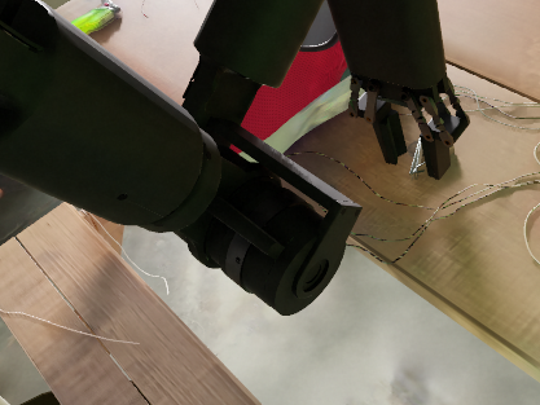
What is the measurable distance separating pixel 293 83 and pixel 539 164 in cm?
26.4

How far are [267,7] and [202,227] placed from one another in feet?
0.474

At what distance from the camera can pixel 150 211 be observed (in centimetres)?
39.6

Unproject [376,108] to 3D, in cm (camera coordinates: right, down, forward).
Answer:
(9.8, -8.7, 69.9)

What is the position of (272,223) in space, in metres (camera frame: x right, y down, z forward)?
(0.002, 0.013, 0.468)

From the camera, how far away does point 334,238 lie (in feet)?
1.547

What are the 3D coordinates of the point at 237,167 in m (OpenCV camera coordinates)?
(-0.020, -0.022, 0.479)

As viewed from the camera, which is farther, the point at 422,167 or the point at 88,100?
the point at 422,167

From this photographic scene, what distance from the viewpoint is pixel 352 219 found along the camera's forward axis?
47.6 cm

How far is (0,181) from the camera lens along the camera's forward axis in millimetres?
2168

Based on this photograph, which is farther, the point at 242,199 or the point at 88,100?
the point at 242,199

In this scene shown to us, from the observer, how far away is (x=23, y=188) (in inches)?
84.26

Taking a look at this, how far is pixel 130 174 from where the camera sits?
36.3 cm

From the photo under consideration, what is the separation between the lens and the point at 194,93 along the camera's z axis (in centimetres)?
51.0

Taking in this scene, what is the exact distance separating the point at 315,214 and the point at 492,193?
0.942 feet

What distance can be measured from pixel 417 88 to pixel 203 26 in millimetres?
211

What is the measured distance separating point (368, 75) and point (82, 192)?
1.188ft

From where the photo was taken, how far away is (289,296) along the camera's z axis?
476 mm

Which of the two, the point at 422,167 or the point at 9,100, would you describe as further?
the point at 422,167

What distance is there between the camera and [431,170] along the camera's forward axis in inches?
28.13

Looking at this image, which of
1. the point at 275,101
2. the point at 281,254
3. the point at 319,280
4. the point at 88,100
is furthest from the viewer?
the point at 275,101

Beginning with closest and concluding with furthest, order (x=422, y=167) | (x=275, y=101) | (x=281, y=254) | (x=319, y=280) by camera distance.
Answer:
(x=281, y=254), (x=319, y=280), (x=422, y=167), (x=275, y=101)

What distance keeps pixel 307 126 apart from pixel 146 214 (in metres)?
0.457
